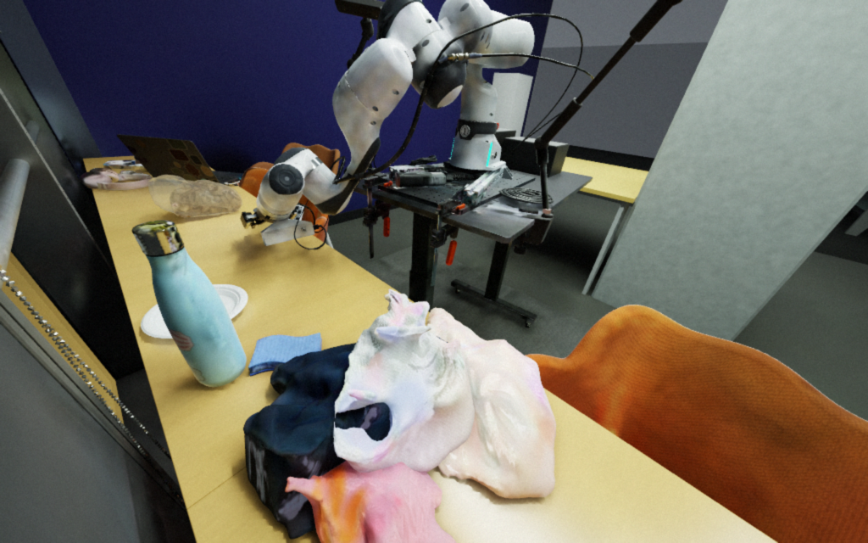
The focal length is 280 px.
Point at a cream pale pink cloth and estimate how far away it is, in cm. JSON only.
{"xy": [503, 406], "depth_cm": 39.9}
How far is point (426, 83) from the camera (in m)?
0.565
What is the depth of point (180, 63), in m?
1.643
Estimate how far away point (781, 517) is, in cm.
46.6
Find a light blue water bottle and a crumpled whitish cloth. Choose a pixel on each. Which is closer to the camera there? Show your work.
Light blue water bottle: at (185, 290), depth: about 35.9 cm
Crumpled whitish cloth: at (399, 353), depth: about 40.1 cm
Comparison: 35.9 < 40.1
Closer: light blue water bottle
